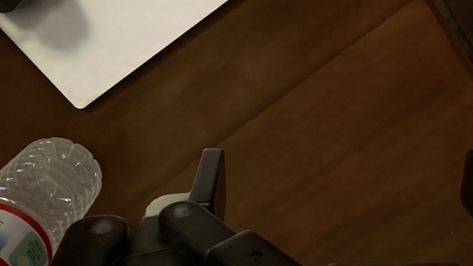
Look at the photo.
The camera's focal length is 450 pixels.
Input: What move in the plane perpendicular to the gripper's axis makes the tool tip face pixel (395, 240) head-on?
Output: Right by 85 mm; down by 163 mm.
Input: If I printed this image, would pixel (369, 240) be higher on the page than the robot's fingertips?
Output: No.
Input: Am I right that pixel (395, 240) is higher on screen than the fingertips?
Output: No.
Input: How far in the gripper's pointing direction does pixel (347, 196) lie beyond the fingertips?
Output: 164 mm.
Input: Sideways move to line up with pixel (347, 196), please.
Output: Right by 40 mm.
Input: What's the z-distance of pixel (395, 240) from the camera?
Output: 389 mm.
